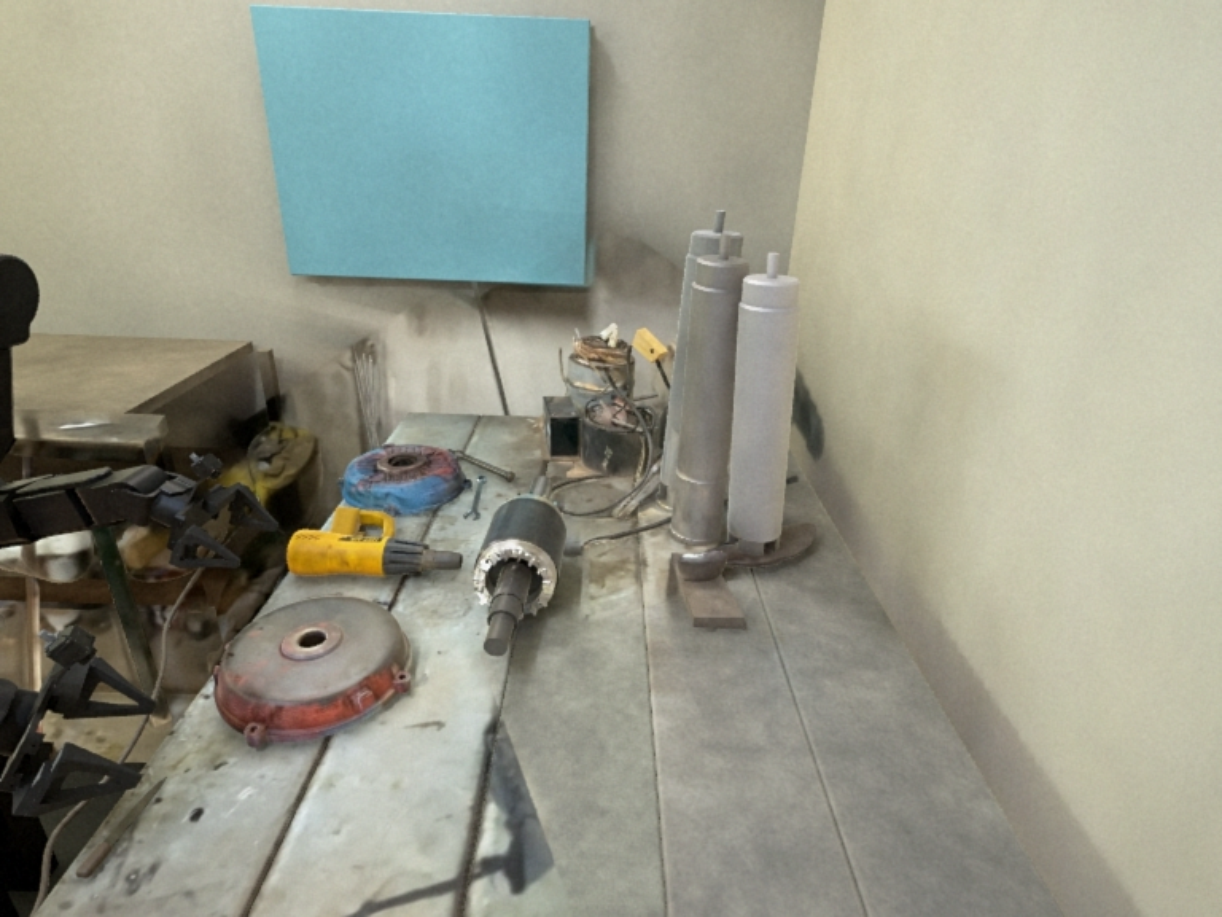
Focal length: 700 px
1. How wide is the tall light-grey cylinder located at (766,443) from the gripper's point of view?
About 3 inches.
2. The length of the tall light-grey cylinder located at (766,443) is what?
About 19 inches.
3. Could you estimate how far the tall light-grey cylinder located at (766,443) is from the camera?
About 42 inches.
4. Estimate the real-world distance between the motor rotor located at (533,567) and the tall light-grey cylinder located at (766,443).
About 16 inches.
